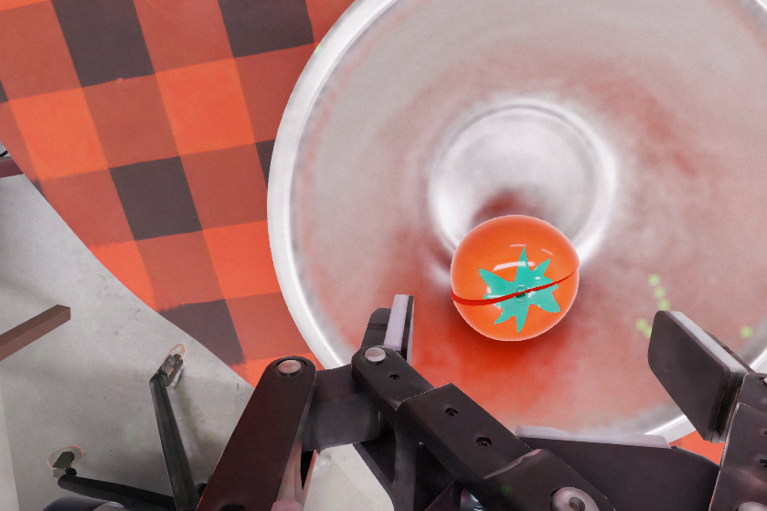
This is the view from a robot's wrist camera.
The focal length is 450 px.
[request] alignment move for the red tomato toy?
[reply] 0.6 cm left and 0.6 cm up
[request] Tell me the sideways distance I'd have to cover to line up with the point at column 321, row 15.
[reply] 8.8 cm left
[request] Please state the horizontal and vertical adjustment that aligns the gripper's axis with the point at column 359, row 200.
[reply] 6.7 cm left and 3.2 cm up
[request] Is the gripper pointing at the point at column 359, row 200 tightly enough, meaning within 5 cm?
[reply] no
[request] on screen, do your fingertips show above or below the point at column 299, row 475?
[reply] above
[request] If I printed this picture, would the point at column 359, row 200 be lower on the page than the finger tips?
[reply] no
